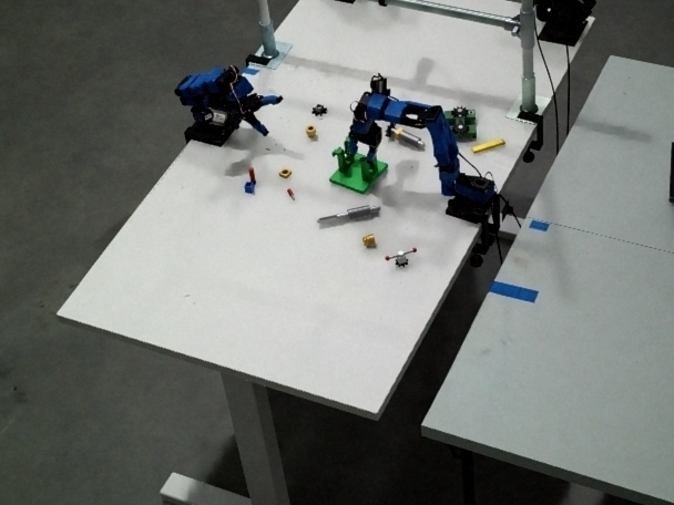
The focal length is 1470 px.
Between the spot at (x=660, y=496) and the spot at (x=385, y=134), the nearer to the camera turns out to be the spot at (x=660, y=496).
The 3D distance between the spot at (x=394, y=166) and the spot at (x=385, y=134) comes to 12 cm.
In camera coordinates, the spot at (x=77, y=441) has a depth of 387 cm.
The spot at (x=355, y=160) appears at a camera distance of 341 cm.
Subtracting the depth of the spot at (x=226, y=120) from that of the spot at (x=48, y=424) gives 55 cm.
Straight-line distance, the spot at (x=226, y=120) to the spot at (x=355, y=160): 31 cm.
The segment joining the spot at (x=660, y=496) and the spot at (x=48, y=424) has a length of 183 cm.
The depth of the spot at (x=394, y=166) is 340 cm.
